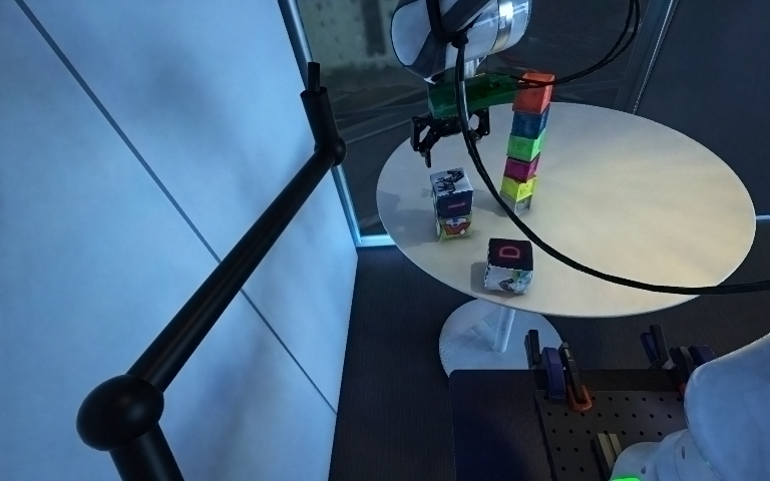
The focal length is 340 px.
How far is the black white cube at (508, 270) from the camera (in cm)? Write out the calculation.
Actual size ≈ 10.6 cm
Edge pixels: (506, 291), (512, 239)
Size in pixels = √((512 − 506)² + (291 − 239)²) = 52 px
Depth = focal length × actual size / size in pixels = 340 × 10.6 / 52 = 69.3 cm
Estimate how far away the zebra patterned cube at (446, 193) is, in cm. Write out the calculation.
Actual size ≈ 10.5 cm
Edge pixels: (442, 171), (452, 217)
Size in pixels = √((452 − 442)² + (217 − 171)²) = 47 px
Depth = focal length × actual size / size in pixels = 340 × 10.5 / 47 = 76.0 cm
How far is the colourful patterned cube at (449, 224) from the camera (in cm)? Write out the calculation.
Actual size ≈ 8.0 cm
Edge pixels: (436, 224), (470, 224)
Size in pixels = 470 − 436 = 34 px
Depth = focal length × actual size / size in pixels = 340 × 8.0 / 34 = 80.0 cm
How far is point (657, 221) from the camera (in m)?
0.77
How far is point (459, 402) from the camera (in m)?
0.60
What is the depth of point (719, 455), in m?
0.21
